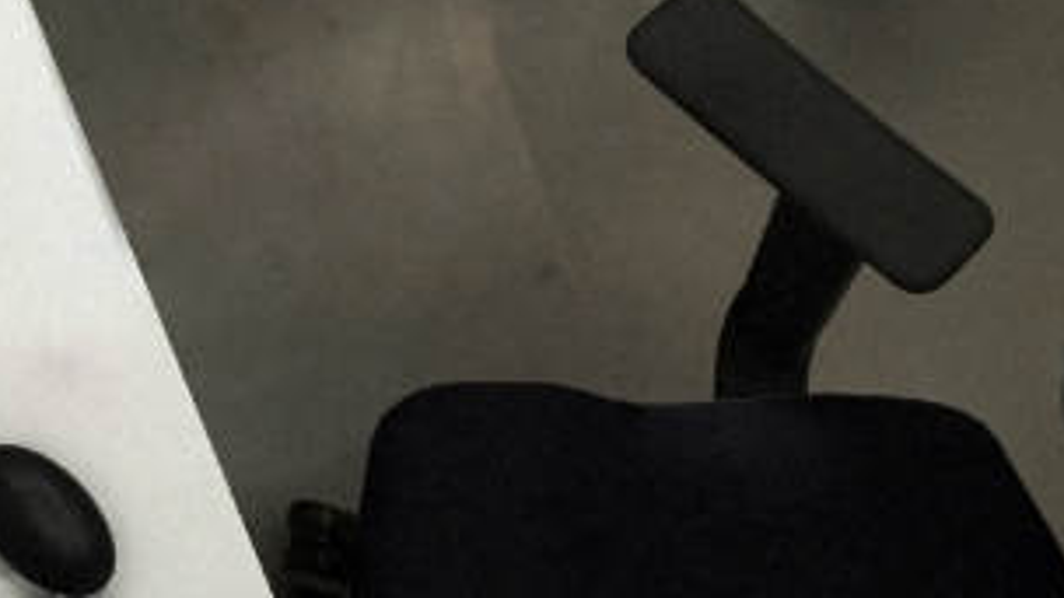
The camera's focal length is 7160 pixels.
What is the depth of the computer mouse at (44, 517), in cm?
394.1
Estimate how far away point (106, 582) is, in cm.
399.0
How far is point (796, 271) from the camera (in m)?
4.276
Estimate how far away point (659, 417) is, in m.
4.283
